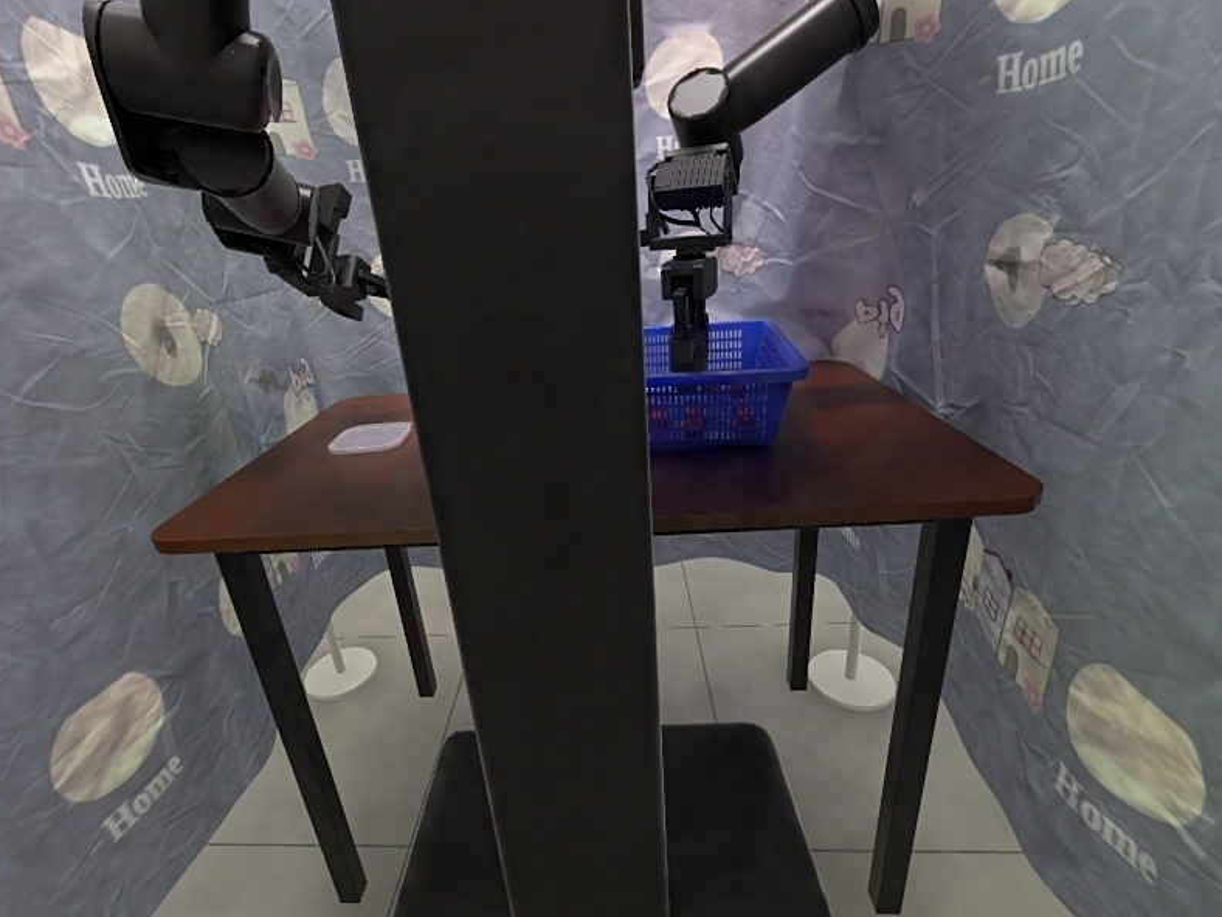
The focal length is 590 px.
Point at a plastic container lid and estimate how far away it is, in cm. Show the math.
Pixel: (390, 439)
Edges: (332, 442), (409, 434)
Apparent size = √((409 - 332)² + (442 - 434)²) = 77 px
Real size ≈ 12.5 cm
Distance from the camera = focal length · real size / apparent size = 590 · 12.5 / 77 = 95.8 cm
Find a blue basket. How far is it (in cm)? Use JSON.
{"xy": [771, 354], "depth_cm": 87.0}
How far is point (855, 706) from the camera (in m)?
1.28
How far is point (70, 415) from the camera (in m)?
0.68
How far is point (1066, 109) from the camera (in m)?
0.59
